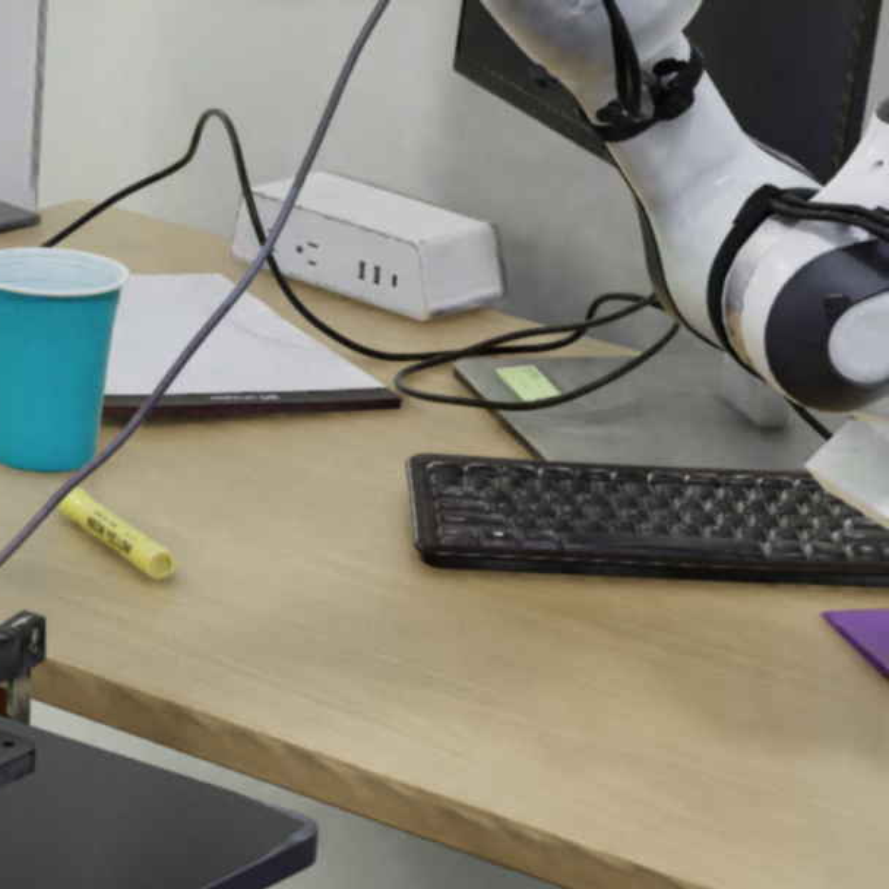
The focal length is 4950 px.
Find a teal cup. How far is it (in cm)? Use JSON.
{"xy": [76, 310], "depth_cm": 292.1}
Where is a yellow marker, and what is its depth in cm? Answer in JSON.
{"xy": [100, 516], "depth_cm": 284.1}
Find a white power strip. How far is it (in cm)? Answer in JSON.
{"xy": [341, 240], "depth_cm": 333.7}
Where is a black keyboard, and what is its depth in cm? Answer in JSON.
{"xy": [649, 540], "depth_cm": 284.2}
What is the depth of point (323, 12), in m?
3.48
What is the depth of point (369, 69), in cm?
346.9
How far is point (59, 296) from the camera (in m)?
2.91
